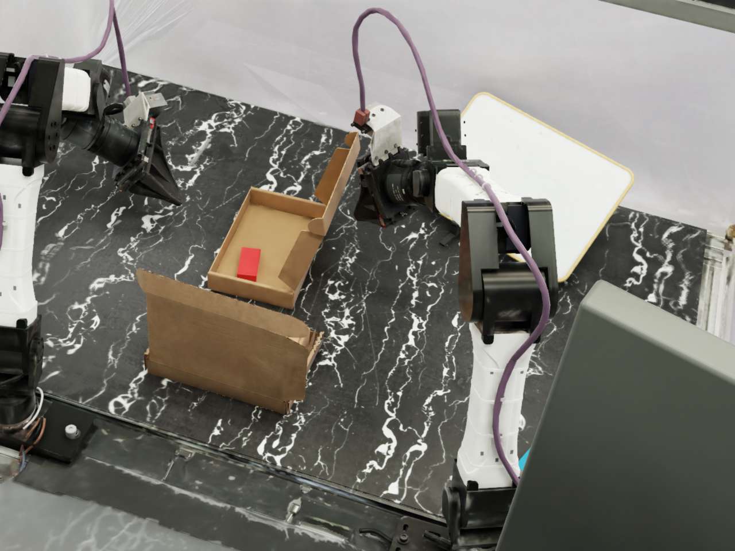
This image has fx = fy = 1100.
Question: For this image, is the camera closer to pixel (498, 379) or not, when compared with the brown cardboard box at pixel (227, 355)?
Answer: Yes

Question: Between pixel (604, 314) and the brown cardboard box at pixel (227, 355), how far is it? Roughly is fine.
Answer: Approximately 3 feet

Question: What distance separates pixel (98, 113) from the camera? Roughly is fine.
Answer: Approximately 5 feet

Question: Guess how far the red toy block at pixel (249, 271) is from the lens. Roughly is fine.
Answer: Approximately 5 feet

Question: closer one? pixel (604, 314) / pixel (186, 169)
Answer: Pixel (604, 314)

